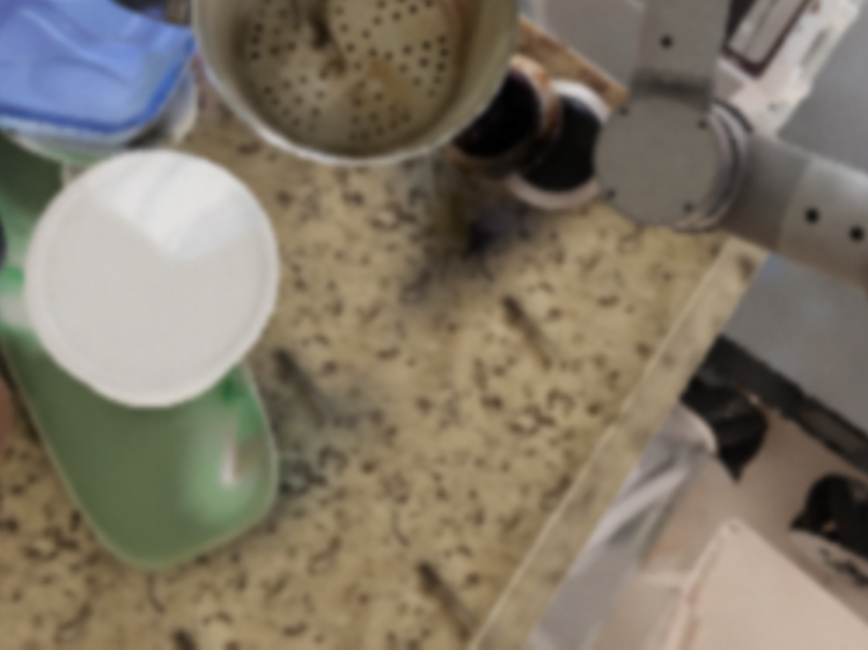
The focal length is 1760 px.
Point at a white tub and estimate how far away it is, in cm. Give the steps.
Location: (161, 262)
Endpoints: (61, 364), (240, 184)
Size in the image = √((240 − 61)² + (364 − 184)²) = 254 px
Real size ≈ 12.7 cm
Distance = focal length × real size / size in the image = 1760 × 12.7 / 254 = 88.0 cm
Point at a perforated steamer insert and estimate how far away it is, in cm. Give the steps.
Location: (341, 71)
Endpoints: (236, 50), (457, 50)
Size in the image = 457 − 236 = 221 px
Real size ≈ 13.2 cm
Distance = focal length × real size / size in the image = 1760 × 13.2 / 221 = 105.1 cm
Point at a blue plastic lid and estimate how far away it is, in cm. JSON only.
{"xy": [5, 19], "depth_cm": 103.0}
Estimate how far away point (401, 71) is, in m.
1.074
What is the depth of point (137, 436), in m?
1.014
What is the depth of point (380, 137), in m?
1.060
